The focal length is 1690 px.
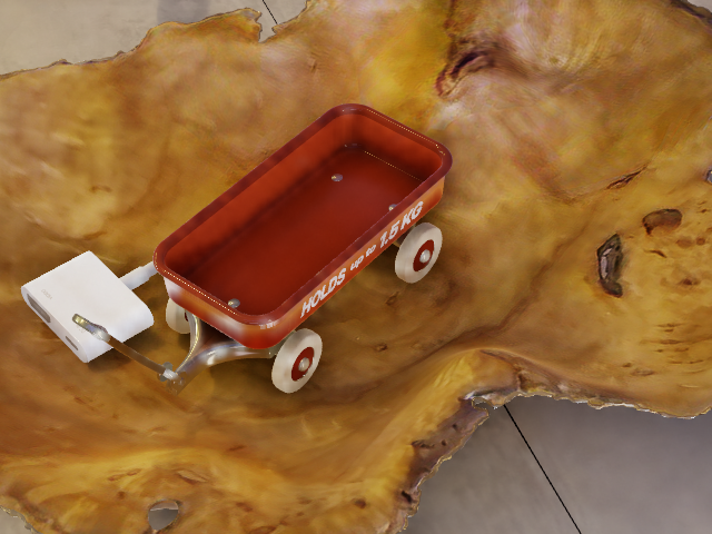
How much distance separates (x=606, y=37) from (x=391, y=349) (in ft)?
0.49

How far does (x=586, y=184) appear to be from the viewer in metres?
0.58

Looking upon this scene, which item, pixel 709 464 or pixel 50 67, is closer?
pixel 709 464

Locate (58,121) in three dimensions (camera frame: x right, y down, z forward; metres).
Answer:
(-0.104, -0.051, 0.589)

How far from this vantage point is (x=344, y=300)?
565 mm

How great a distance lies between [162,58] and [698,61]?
188mm

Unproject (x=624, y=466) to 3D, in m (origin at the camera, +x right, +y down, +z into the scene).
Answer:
(0.084, 0.062, 0.524)

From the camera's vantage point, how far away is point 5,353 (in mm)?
527

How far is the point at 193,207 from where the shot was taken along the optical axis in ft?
1.94

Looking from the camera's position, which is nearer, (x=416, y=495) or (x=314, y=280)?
(x=416, y=495)

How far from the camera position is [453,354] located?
52.3 cm

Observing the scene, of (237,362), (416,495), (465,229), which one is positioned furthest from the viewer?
(465,229)

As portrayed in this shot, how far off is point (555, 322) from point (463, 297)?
0.118ft

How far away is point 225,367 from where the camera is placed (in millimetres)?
541

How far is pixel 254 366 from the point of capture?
54.3cm

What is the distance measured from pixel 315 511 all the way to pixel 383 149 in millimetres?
152

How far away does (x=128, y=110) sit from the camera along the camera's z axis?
1.948ft
